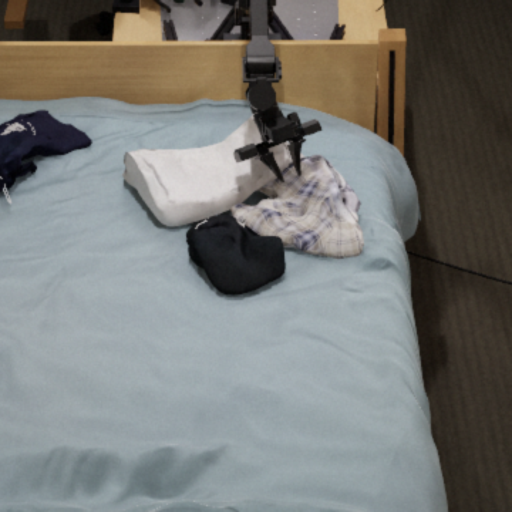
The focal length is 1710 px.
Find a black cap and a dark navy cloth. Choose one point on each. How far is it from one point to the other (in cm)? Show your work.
Black cap: pixel (238, 269), depth ≈ 343.0 cm
Dark navy cloth: pixel (61, 140), depth ≈ 384.8 cm
Difference across the image ≈ 47.4 cm
Depth difference = 384.8 − 343.0 = 41.8 cm
Total distance = √(difference across the image² + depth difference²) = √(47.4² + 41.8²) = 63.2 cm
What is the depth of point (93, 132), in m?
3.930
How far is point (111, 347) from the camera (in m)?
3.293
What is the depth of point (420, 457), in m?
3.050
